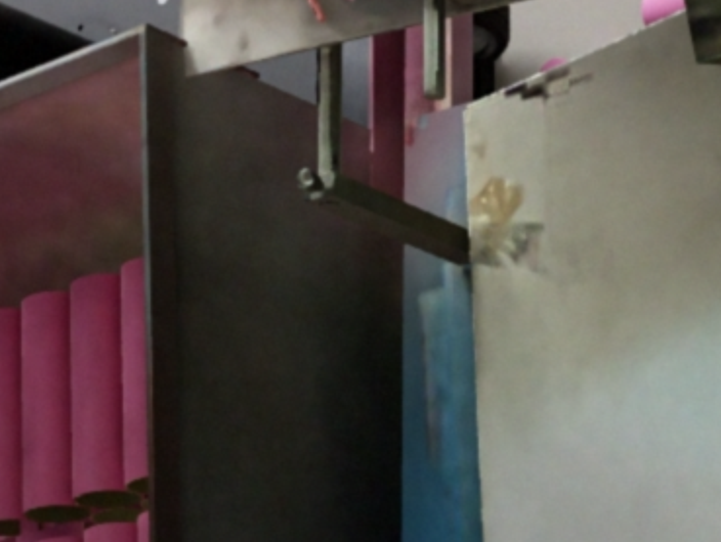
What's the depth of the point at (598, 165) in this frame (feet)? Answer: 5.7 ft.
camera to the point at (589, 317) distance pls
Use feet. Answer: 5.6 ft.
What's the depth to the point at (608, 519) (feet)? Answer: 5.5 ft.
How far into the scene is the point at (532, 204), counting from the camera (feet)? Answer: 5.8 ft.
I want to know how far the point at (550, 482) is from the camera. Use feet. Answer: 5.6 ft.
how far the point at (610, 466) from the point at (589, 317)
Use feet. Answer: 0.3 ft.
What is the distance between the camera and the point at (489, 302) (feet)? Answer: 5.8 ft.
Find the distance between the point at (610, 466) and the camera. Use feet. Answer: 5.5 ft.
